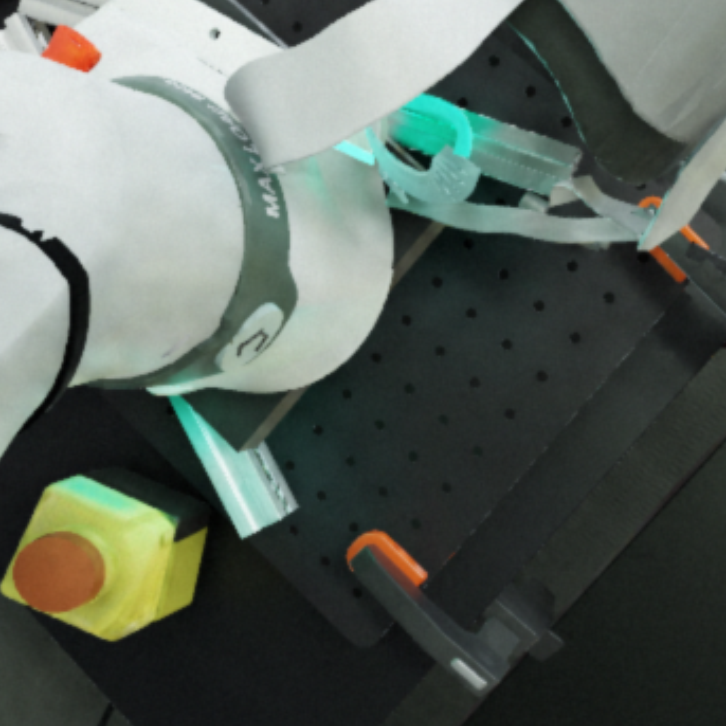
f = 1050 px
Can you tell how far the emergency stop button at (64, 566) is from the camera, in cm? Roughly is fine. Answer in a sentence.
That's 53 centimetres.
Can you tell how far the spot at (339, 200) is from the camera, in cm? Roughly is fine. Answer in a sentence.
That's 46 centimetres.
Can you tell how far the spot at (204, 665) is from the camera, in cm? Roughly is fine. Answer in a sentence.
That's 63 centimetres.
